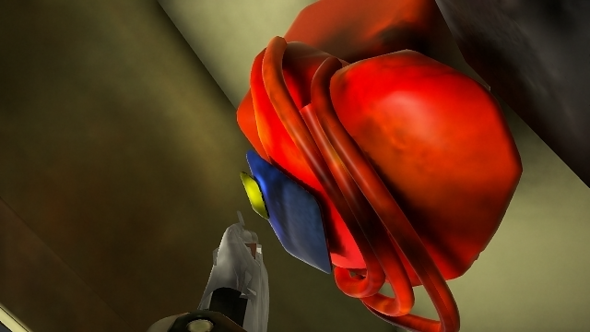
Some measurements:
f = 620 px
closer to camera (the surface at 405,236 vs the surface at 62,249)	the surface at 405,236
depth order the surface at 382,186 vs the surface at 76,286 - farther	the surface at 76,286
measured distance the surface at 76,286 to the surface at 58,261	1 cm
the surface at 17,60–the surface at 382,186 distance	15 cm
